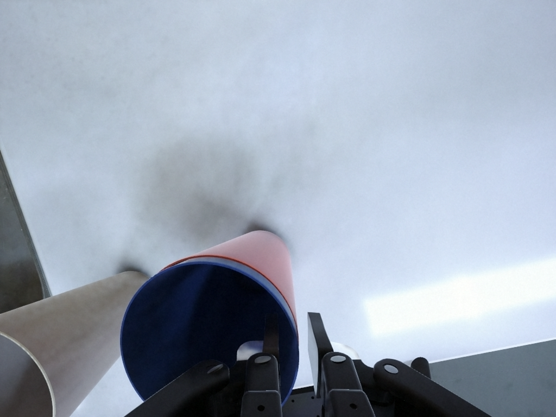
**In this image, which is closer: the red cup at pixel (264, 251) or point (171, 132)?**
The red cup at pixel (264, 251)

**camera to point (161, 165) distance pls**
Roughly 12 inches

**How far would I have to move to get from point (70, 172) to the red cup at pixel (264, 251) in a straight line?**
Roughly 10 inches

**Please report the distance between the lens and point (244, 158).**
Roughly 12 inches

**From the camera, how far is point (48, 323)?**
Roughly 8 inches

**Please identify which of point (541, 382) and point (70, 172) is nearest the camera.**
Point (70, 172)

